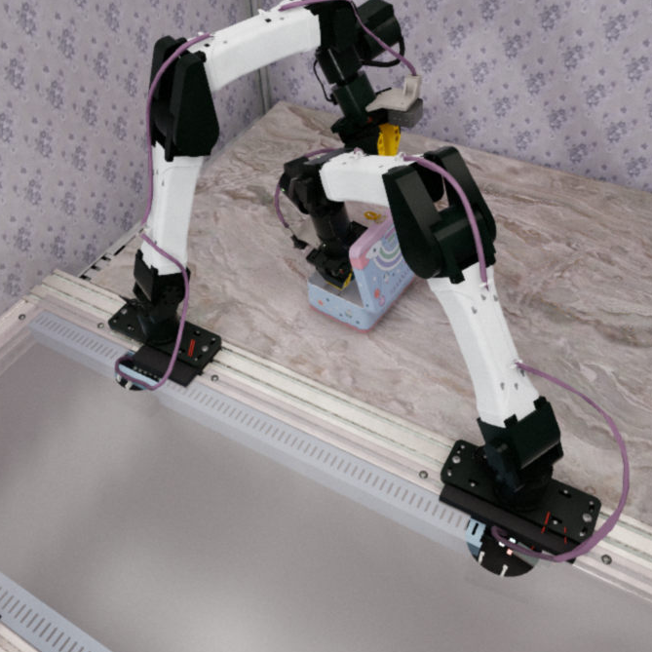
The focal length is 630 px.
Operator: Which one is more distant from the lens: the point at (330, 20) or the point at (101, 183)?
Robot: point at (101, 183)
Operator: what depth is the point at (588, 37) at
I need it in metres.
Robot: 1.168
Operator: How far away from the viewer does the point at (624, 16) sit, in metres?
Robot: 1.115
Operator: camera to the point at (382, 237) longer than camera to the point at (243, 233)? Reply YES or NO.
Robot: NO
